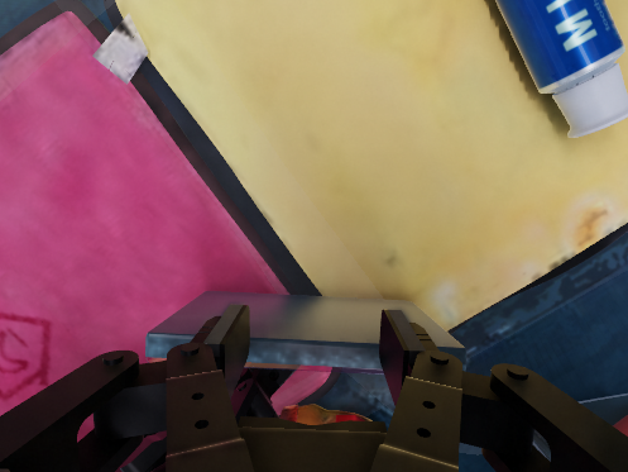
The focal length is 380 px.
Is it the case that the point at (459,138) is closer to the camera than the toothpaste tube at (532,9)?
nope
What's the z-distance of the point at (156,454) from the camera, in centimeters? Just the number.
16
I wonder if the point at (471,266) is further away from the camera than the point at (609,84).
yep
